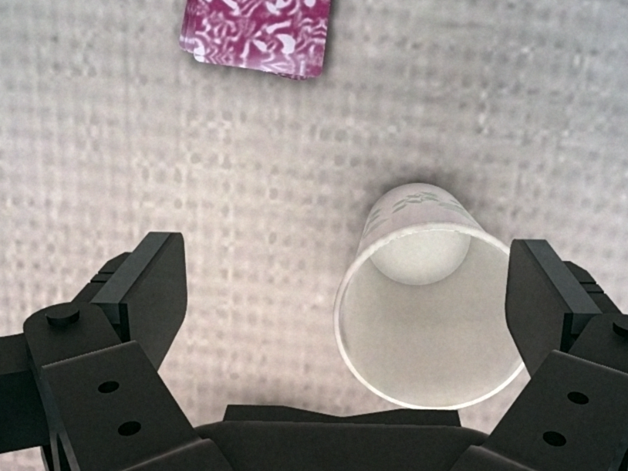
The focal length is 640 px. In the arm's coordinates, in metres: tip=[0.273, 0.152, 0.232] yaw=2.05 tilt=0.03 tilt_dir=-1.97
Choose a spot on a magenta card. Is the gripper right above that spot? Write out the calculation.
Magenta card: pixel (191, 26)
Where the gripper would land: (355, 137)
Gap right in the image ≈ -0.073 m
Gap up in the image ≈ 0.049 m
Image right, in the arm's axes = (cos(yaw), sin(yaw)) = (cos(2.05), sin(2.05)) = (-0.461, 0.887)
Image up, in the arm's axes = (-sin(yaw), cos(yaw)) = (-0.887, -0.461)
Move = gap right × image right + gap up × image up = -0.073 × (-0.461, 0.887) + 0.049 × (-0.887, -0.461) = (-0.010, -0.087) m
New position = tip + move = (0.273, 0.152) + (-0.010, -0.087) = (0.263, 0.065) m
Distance to move = √((-0.010)² + (-0.087)²) = 0.088 m
Lined up (within 0.02 m)? 0.088 ≥ 0.02, so no
